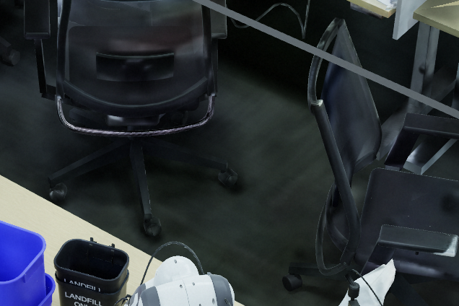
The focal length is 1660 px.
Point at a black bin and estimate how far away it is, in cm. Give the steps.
Pixel: (79, 272)
Endpoints: (57, 253), (126, 273)
Span in pixels = sqrt((126 - 57)^2 + (273 - 253)^2) = 72 px
Real span: about 19.9 cm
Distance = focal length * real span / span in pixels = 1660 * 19.9 / 72 = 458.8 cm
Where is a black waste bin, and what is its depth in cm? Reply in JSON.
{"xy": [82, 297], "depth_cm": 448.7}
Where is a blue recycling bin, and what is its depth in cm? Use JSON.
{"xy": [20, 297], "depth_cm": 413.4}
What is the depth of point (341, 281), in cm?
580.0
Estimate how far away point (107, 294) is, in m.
4.437
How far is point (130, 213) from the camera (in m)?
6.035
